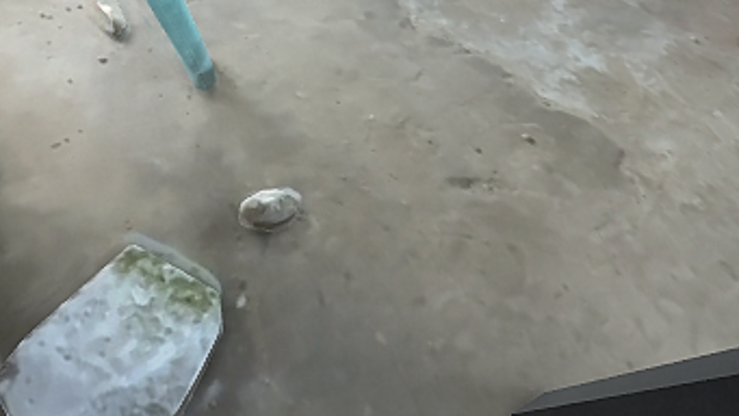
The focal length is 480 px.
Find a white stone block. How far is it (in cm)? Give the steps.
Position in the image: (139, 323)
Endpoints: (46, 318), (190, 398)
Span in pixels = √((190 - 46)² + (398 - 318)²) = 165 px
Actual span ≈ 14.0 cm
Depth = focal length × actual span / span in pixels = 480 × 14.0 / 165 = 40.7 cm
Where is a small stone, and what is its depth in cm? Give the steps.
Position in the image: (258, 206)
Endpoints: (238, 210), (299, 210)
Span in pixels = 299 - 238 = 61 px
Actual span ≈ 6.7 cm
Depth = focal length × actual span / span in pixels = 480 × 6.7 / 61 = 52.7 cm
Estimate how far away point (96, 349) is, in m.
0.406
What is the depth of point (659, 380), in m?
0.309
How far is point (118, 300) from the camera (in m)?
0.447
